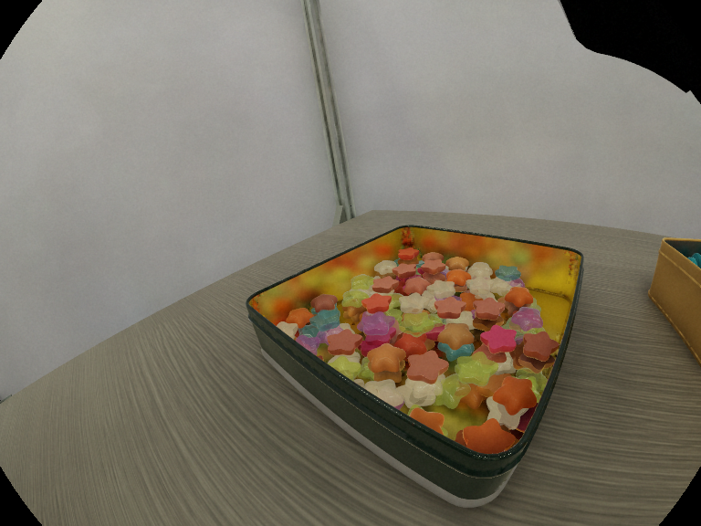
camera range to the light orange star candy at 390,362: 5.1 inches.
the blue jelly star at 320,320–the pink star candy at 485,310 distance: 4.0 inches.
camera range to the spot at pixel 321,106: 19.5 inches.
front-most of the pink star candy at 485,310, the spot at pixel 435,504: The spot at pixel 435,504.
